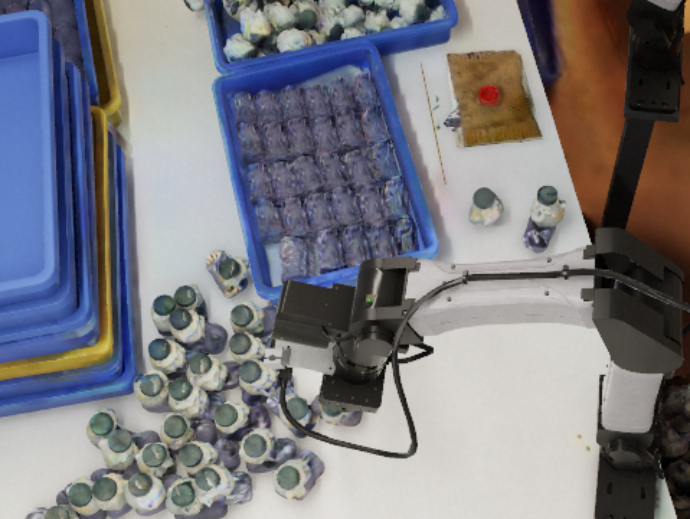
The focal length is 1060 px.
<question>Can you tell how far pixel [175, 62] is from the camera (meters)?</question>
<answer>Approximately 1.67m.</answer>
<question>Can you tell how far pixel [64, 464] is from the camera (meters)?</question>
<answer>Approximately 1.37m.</answer>
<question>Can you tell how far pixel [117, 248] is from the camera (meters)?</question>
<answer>Approximately 1.40m.</answer>
